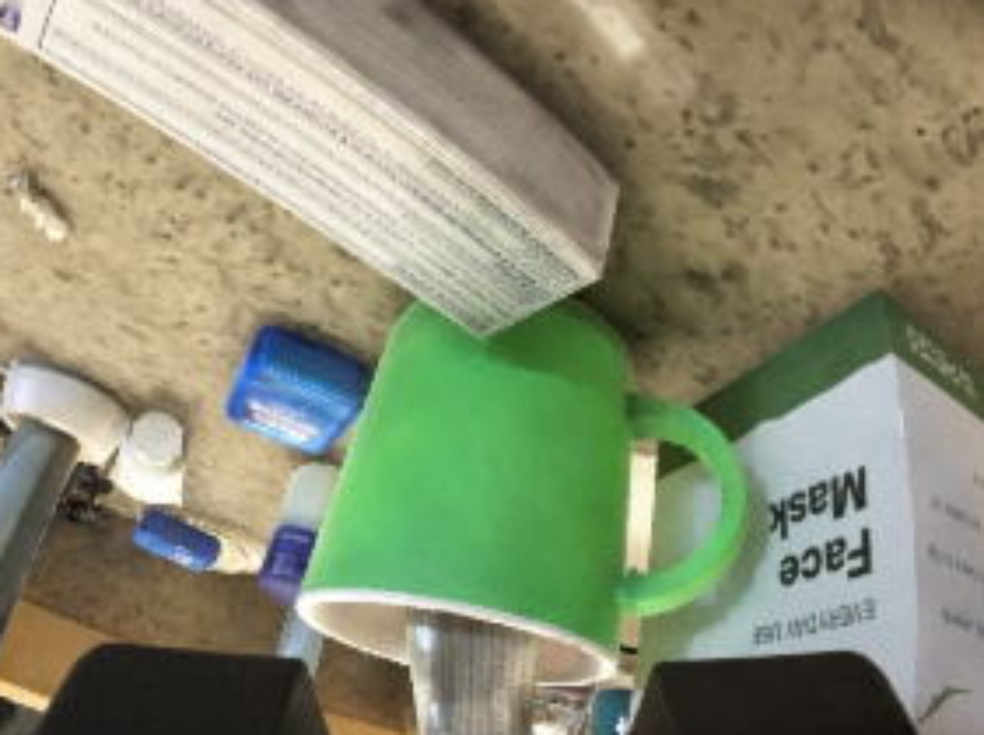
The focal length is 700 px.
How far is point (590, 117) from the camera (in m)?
0.125
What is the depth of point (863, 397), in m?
0.141
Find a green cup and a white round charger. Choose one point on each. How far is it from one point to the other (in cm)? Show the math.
Green cup: pixel (488, 481), depth ≈ 14.1 cm
White round charger: pixel (57, 393), depth ≈ 25.5 cm
Gap across the image ≈ 17.6 cm
Depth gap = 25.5 - 14.1 = 11.4 cm
Total distance = √(gap across the image² + depth gap²) = √(17.6² + 11.4²) = 21.0 cm
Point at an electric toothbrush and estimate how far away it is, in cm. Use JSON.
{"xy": [33, 463], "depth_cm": 24.9}
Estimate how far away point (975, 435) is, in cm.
14.2
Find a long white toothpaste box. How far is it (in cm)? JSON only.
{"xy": [460, 141], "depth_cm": 10.6}
